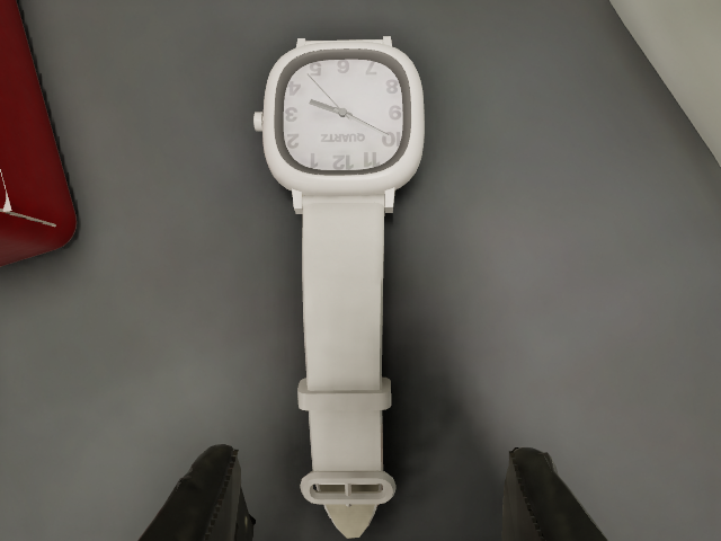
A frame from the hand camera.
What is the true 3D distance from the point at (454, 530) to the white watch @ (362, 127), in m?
0.089 m

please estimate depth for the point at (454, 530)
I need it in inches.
6.1 in

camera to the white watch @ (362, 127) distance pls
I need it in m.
0.145 m

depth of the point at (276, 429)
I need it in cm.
15.9 cm

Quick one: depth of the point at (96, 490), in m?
0.159 m

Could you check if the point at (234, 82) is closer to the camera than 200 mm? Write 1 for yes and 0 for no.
1

